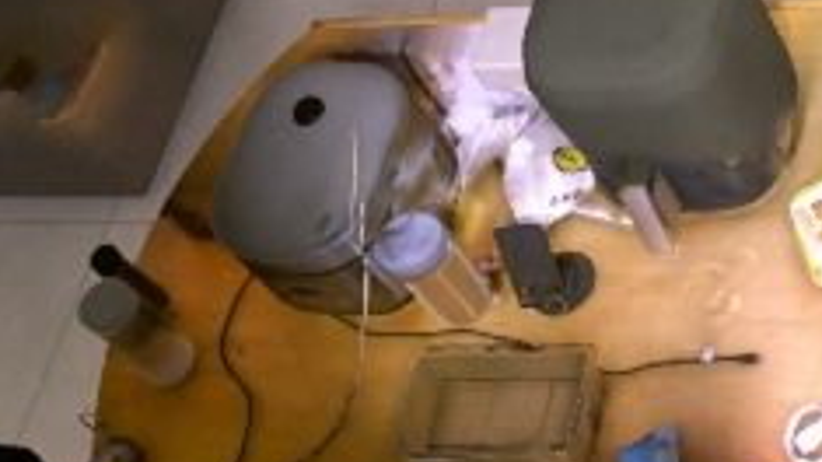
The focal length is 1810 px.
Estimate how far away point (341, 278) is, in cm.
219.0
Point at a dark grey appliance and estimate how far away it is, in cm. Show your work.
Pixel: (697, 82)
Edge pixels: (563, 133), (766, 6)
Span in pixels = √((766 − 563)² + (133 − 6)²) = 239 px
True span ≈ 27.8 cm
Depth = focal length × true span / span in pixels = 1810 × 27.8 / 239 = 210.5 cm
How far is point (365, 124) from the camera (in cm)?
219.0
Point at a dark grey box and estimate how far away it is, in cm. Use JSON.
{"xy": [61, 82], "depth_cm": 342.1}
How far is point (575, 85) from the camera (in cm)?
200.4
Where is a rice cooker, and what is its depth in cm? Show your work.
Pixel: (285, 169)
Edge pixels: (283, 304), (393, 73)
Span in pixels = √((393 − 283)² + (304 − 73)²) = 256 px
True span ≈ 32.1 cm
Depth = focal length × true span / span in pixels = 1810 × 32.1 / 256 = 227.0 cm
